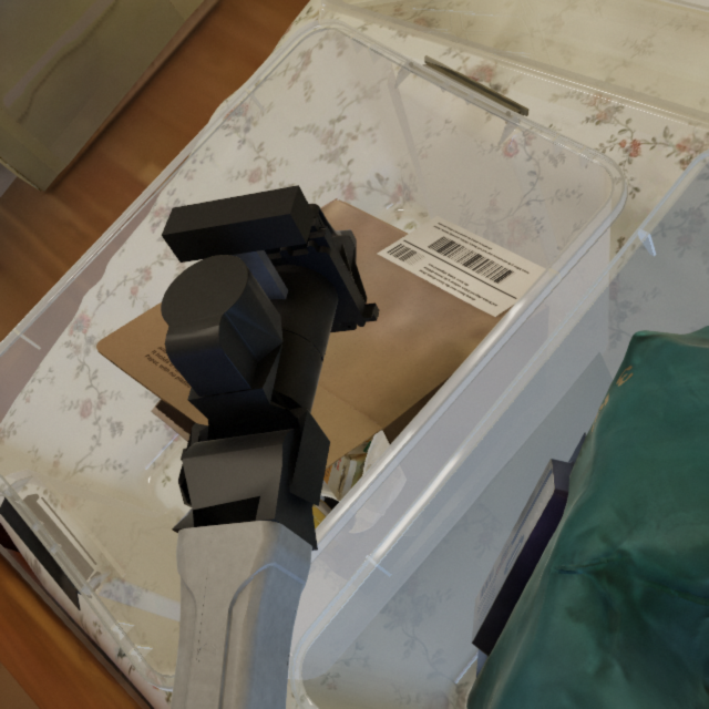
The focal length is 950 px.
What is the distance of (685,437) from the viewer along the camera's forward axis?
2.095ft

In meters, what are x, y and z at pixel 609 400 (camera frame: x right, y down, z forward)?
(0.194, 0.035, 0.722)

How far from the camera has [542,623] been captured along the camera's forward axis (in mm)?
592

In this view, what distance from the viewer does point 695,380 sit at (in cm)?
68.0

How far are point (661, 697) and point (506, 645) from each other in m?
0.127

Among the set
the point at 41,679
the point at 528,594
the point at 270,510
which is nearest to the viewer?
the point at 270,510

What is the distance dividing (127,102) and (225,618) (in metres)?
2.288

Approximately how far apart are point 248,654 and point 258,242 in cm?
24.2

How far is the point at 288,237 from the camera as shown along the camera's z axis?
574 mm

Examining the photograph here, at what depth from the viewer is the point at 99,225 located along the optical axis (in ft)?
7.943

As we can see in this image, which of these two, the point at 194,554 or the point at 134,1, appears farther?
the point at 134,1

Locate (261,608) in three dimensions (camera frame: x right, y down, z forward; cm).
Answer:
(-4.9, 13.5, 50.4)

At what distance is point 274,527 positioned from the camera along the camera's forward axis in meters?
0.519

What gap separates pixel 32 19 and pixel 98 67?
224 millimetres

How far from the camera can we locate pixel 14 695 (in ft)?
6.462

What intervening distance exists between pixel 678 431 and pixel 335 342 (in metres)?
0.328

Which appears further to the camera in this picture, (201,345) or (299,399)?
(299,399)

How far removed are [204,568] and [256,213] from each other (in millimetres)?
210

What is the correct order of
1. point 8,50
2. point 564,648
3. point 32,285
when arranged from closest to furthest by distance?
point 564,648
point 8,50
point 32,285

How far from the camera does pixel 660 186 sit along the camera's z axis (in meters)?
0.994

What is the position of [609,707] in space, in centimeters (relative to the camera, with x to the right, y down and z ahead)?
(14.7, 20.3, 54.4)

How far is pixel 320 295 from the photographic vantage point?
634 mm

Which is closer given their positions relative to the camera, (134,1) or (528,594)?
(528,594)
